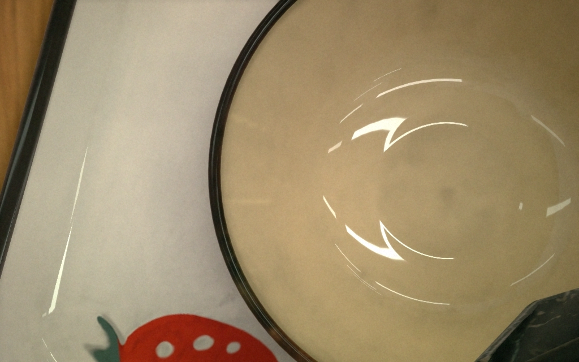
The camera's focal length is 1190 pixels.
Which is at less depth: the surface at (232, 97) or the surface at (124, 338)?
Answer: The surface at (232, 97).
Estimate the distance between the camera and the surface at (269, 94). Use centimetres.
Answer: 33.3 centimetres.
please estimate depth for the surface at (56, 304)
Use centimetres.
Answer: 38.1 centimetres.
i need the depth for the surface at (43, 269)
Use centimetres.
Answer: 37.9 centimetres.
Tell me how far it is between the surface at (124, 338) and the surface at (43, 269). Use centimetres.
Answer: 3.4 centimetres.
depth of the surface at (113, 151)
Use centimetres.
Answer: 38.6 centimetres.
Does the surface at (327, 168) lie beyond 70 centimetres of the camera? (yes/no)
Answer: No.
